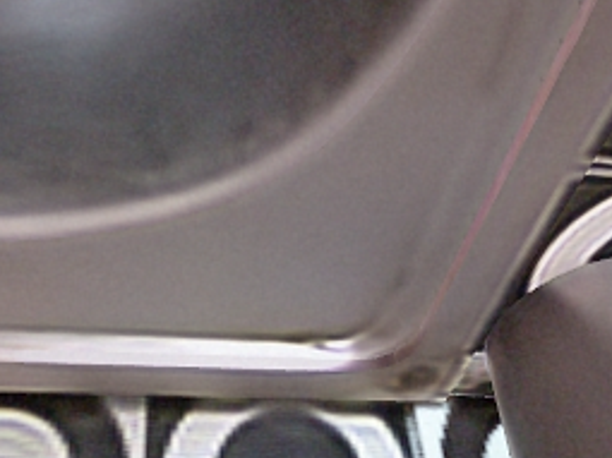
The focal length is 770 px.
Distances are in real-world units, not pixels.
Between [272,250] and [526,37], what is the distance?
0.091 meters

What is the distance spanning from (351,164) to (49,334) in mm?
115

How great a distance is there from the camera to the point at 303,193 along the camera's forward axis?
213 mm

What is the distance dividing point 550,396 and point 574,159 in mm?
71

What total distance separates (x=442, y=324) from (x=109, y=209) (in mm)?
113

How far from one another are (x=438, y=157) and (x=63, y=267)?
111 millimetres

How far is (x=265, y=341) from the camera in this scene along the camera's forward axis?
0.858 feet

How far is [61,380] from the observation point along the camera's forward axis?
25.6 cm

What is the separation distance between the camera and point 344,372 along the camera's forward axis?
269 millimetres

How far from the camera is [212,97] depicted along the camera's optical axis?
0.220m

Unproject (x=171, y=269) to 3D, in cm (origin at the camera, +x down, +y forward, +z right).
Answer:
(1.2, 23.1, -4.0)

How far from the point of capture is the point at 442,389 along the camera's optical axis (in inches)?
11.17

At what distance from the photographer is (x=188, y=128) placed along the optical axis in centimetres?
21.9

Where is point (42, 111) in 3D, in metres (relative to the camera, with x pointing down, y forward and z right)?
(-0.033, 0.228, -0.076)

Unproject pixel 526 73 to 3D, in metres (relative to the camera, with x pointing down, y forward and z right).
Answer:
(-0.037, 0.191, 0.053)

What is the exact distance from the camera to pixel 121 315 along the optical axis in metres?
0.244

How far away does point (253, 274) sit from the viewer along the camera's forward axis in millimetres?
236

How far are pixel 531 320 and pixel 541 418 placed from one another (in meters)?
0.033
